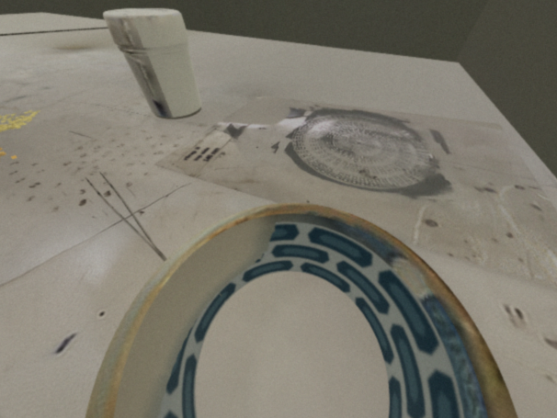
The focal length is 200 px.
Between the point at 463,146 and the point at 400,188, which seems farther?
the point at 463,146

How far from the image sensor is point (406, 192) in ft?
0.521

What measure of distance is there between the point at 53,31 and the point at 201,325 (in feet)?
3.092

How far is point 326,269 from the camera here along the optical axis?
101 mm

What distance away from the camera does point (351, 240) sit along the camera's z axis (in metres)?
0.076

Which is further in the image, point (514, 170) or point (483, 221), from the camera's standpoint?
point (514, 170)

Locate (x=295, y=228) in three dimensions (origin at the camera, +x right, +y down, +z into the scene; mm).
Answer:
(7, 8, 83)

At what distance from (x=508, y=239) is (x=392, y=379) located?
130 millimetres

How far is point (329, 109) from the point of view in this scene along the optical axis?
264 mm

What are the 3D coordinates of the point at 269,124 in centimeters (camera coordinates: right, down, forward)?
(-1.0, -9.8, 23.1)

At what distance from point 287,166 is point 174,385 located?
153mm

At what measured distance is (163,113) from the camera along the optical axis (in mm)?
230

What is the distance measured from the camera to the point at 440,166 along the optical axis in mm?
184

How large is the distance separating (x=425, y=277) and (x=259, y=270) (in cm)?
7.2

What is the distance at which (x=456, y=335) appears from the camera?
0.160ft

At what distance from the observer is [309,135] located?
0.216 meters

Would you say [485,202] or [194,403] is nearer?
[194,403]
